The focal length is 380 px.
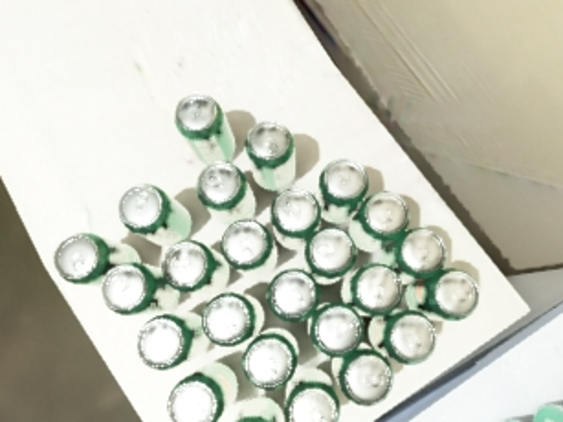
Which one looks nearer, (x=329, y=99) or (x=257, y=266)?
(x=257, y=266)

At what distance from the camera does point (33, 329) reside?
152.7cm

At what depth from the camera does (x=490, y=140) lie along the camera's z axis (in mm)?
1010

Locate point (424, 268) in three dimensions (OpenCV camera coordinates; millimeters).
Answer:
(180, 74, 458)

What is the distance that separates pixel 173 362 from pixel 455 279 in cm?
35.3

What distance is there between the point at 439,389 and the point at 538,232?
25.30 inches

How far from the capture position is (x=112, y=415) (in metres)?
1.434

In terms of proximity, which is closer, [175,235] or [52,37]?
[175,235]

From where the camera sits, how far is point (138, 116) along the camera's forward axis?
0.661 metres

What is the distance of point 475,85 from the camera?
96.5 cm

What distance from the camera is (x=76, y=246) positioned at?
19.19 inches

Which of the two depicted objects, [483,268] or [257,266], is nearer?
[257,266]

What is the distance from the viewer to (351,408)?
52.7cm

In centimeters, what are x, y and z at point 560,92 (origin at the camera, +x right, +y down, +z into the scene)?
(56.3, -23.2, 74.6)

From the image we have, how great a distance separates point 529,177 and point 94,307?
100.1 centimetres

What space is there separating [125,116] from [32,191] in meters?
0.186

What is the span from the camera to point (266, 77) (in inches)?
26.29
